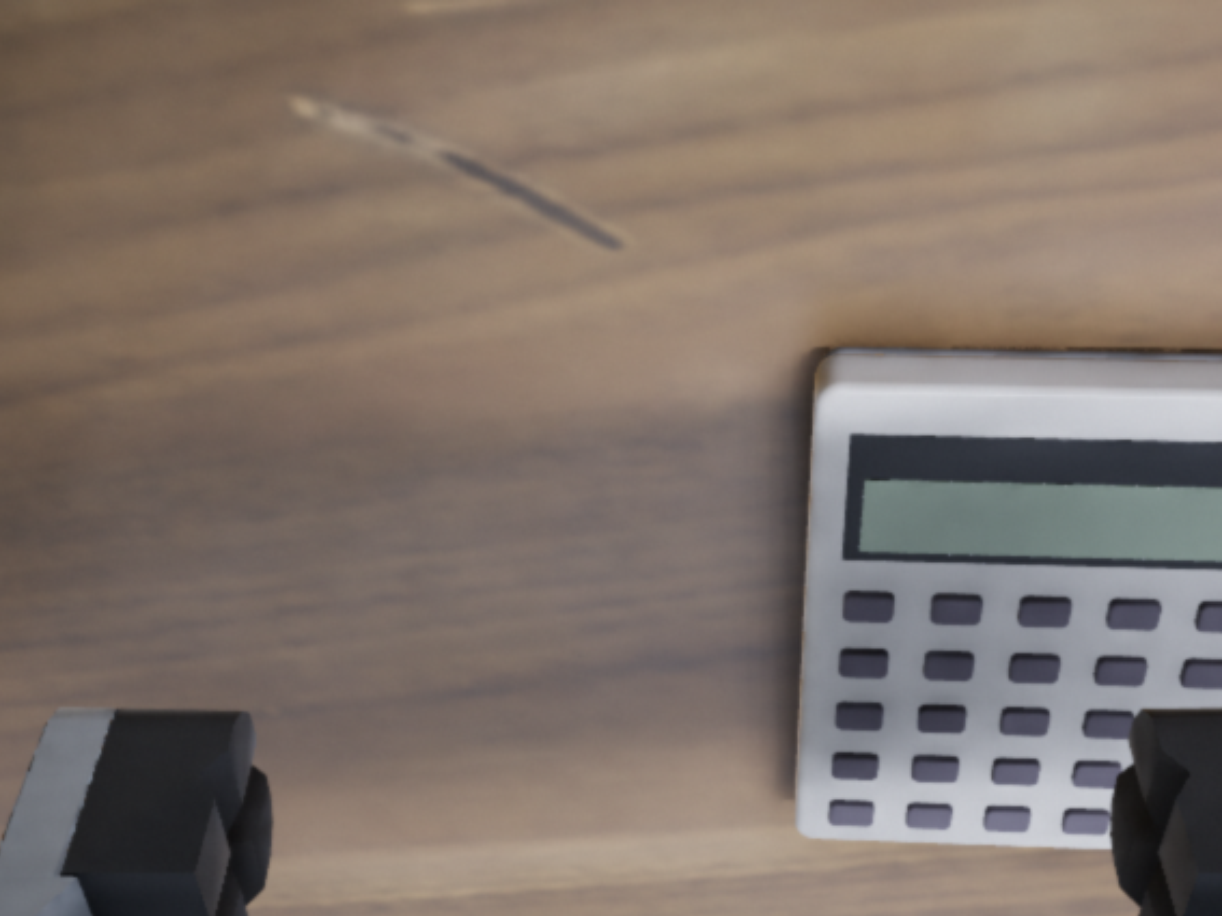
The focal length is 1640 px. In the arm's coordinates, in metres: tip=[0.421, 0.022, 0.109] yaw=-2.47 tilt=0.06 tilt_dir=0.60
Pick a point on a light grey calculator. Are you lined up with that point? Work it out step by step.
Light grey calculator: pixel (1106, 477)
Spot straight below the gripper: (720, 291)
Offset right in the image ≈ 0.045 m
Offset up in the image ≈ -0.016 m
Image right, in the arm's axes = (cos(yaw), sin(yaw)) = (cos(-2.47), sin(-2.47)) = (-0.783, -0.622)
Image up, in the arm's axes = (-sin(yaw), cos(yaw)) = (0.622, -0.783)
Move = offset right * image right + offset up * image up = 0.045 * (-0.783, -0.622) + (-0.016) * (0.622, -0.783) = (-0.045, -0.015) m
Goal = tip + move = (0.421, 0.022) + (-0.045, -0.015) = (0.376, 0.007) m
Length of the move = sqrt((-0.045)^2 + (-0.015)^2) = 0.047 m
Lined up (within 0.02 m)? 0.047 >= 0.02, so no
